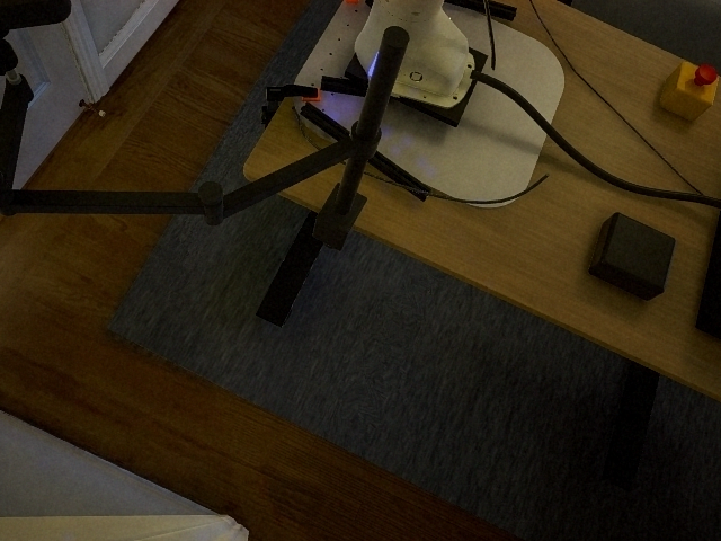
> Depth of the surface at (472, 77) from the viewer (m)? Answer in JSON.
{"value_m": 1.13}
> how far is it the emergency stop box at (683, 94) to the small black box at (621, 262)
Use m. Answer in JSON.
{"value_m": 0.41}
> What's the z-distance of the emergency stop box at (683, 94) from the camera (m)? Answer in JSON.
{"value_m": 1.22}
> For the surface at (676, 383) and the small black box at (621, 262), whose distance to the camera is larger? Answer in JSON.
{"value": "surface at (676, 383)"}
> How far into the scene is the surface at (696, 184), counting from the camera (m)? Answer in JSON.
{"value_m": 1.21}
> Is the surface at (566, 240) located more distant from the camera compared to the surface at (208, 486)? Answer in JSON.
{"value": false}
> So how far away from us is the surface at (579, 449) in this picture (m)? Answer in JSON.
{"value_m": 1.80}
